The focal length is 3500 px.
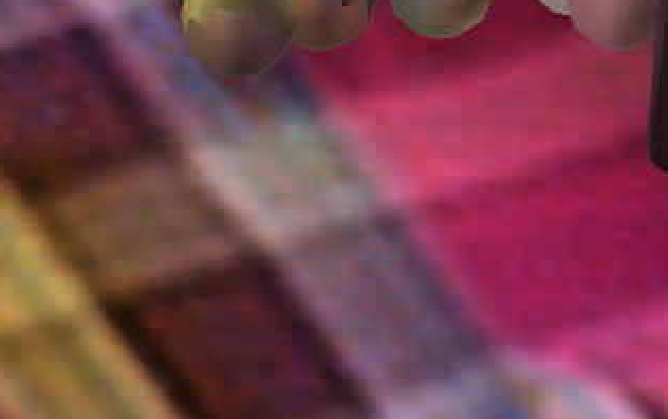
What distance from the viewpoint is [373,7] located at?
31.5 cm

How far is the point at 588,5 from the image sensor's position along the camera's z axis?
0.315m

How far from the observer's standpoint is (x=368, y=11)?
314 mm

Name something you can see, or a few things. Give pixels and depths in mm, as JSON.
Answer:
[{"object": "multicoloured bead string", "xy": [616, 1], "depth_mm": 313}]

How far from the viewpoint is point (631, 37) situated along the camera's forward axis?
1.035 feet

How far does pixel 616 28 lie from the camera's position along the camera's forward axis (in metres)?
0.315
